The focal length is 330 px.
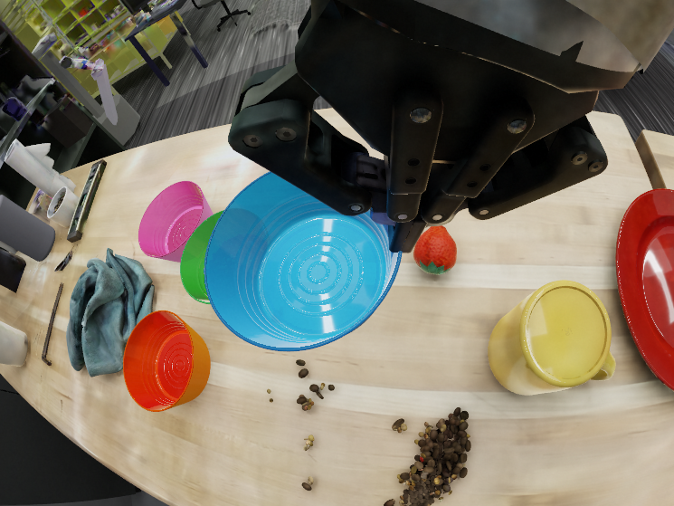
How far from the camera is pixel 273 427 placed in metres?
0.304

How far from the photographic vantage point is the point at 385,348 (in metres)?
0.313

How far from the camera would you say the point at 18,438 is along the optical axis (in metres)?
0.658

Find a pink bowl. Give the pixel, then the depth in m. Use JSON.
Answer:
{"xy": [184, 205], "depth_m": 0.452}

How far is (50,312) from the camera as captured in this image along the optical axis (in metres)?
0.476

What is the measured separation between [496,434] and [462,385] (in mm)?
61

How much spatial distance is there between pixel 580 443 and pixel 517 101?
1.094ft

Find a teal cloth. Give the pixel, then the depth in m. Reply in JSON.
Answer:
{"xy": [102, 342], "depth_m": 0.358}

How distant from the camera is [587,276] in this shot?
282 mm

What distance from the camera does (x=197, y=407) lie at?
0.331 metres

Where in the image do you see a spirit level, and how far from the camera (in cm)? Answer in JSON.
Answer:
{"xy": [76, 233], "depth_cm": 51.7}

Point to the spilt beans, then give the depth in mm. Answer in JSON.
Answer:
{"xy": [462, 458], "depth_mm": 241}

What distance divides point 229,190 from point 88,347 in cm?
30.7

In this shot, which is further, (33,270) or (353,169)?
(33,270)

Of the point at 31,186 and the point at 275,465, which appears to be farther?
the point at 31,186

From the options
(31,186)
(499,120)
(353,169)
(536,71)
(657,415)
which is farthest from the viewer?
(31,186)

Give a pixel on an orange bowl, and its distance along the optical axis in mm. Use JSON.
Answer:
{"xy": [170, 365], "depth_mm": 358}

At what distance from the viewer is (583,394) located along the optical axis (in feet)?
0.779

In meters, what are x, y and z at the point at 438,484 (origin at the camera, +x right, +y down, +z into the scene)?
(0.092, 0.208, 0.233)

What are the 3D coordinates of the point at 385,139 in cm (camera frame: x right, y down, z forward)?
(1.4, -3.2, 8.8)

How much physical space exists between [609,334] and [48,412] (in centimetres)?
79.7

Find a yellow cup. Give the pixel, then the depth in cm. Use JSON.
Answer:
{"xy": [569, 330], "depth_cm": 18.8}

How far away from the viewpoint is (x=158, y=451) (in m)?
0.316
